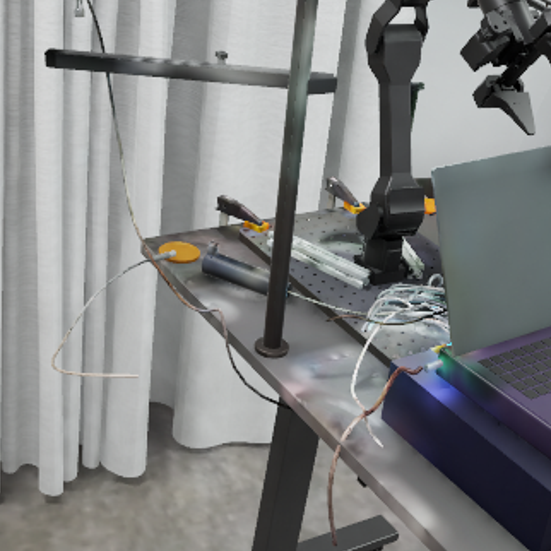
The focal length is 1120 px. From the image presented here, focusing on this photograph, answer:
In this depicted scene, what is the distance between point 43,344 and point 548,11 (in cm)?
136.4

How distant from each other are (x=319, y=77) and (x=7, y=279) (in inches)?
44.08

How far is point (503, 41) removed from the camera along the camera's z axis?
55.36 inches

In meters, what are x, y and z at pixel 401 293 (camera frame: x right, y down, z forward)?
(0.201, 0.029, 1.794)

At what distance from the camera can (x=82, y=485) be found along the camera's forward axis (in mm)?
2611

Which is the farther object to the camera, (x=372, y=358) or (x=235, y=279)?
(x=235, y=279)

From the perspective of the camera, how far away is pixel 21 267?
238.0 centimetres

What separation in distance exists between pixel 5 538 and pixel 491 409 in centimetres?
141.6

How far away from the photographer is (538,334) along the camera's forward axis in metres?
1.482

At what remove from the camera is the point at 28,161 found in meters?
2.286

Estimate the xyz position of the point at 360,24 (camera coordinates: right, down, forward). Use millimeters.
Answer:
(183, -540, 2417)

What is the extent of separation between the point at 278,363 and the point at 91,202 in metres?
0.866

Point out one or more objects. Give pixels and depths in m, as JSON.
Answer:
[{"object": "laptop", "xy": [531, 269], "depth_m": 1.477}, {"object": "dark box", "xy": [503, 461], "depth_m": 1.313}, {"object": "dark cylinder", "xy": [255, 278], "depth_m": 1.753}]

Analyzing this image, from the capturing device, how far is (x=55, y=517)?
2.506 m

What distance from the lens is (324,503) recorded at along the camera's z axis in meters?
2.656

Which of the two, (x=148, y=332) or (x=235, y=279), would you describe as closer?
(x=235, y=279)

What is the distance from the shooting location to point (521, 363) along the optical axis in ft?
4.627
